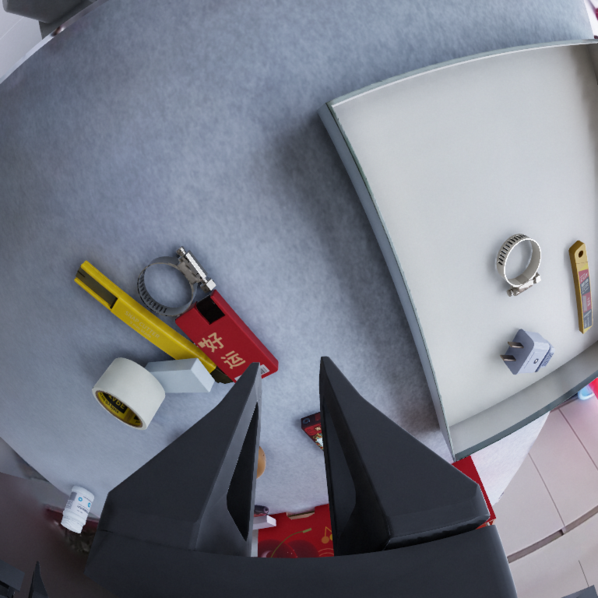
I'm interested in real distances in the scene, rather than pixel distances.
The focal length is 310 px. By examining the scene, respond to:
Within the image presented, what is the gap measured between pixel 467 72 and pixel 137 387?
277mm

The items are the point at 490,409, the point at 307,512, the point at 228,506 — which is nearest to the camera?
the point at 228,506

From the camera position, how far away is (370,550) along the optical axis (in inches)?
1.64

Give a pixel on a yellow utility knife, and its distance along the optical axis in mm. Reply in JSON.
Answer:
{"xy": [100, 283], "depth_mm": 166}

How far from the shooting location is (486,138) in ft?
0.445

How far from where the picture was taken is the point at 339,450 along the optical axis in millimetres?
92

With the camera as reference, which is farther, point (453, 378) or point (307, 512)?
point (307, 512)

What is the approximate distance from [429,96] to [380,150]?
0.137ft

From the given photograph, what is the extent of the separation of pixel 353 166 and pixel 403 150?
0.139 ft

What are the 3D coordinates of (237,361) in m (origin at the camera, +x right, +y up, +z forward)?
(-0.041, -0.041, 0.197)

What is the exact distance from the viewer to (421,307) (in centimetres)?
19.0

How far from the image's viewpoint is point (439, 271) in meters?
0.177

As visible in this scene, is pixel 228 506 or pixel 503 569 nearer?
pixel 503 569

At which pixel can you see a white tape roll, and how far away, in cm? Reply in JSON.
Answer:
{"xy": [135, 408], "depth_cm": 17.5}

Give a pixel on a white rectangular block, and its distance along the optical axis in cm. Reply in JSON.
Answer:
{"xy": [177, 377], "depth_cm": 18.9}

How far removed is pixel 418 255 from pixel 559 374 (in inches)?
9.02

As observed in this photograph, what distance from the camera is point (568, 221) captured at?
15.9 centimetres

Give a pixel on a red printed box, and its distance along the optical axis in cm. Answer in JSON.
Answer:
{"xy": [215, 341], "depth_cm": 18.8}

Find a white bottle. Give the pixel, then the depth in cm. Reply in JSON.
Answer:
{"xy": [72, 511], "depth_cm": 30.1}

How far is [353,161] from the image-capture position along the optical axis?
0.379 ft

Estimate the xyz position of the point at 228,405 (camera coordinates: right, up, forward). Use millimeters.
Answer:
(-19, -28, 78)

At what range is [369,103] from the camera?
0.129m

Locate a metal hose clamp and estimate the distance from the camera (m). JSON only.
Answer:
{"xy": [195, 273], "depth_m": 0.164}
